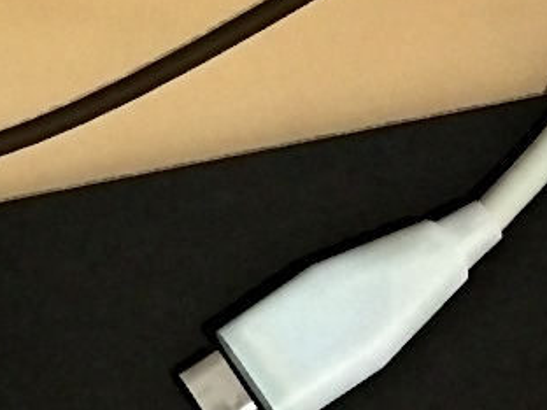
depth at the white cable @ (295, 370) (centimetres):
32
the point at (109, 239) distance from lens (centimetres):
33
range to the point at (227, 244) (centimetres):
33
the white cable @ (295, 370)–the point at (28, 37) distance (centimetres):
8
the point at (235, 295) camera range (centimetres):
33
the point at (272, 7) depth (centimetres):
34
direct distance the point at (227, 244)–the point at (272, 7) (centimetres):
4
